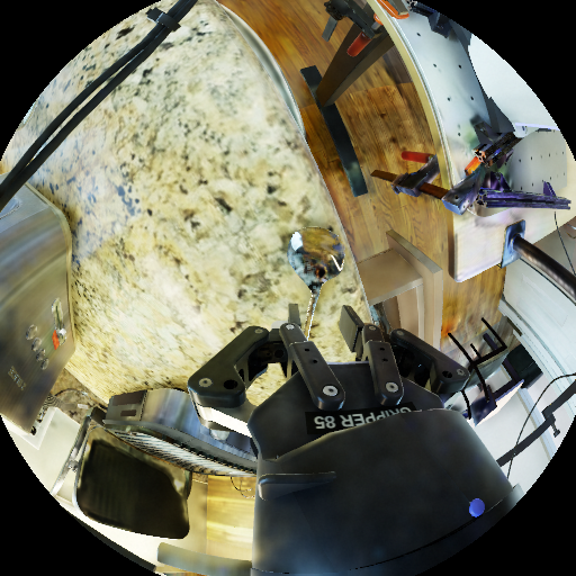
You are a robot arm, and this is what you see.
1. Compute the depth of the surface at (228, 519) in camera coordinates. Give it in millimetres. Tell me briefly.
Close to 377 mm.
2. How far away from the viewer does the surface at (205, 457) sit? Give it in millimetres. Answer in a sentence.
It's about 241 mm away.
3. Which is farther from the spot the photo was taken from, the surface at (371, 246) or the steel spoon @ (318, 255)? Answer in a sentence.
I'd go with the surface at (371, 246).
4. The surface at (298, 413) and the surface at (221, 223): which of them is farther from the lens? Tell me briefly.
The surface at (221, 223), by depth.
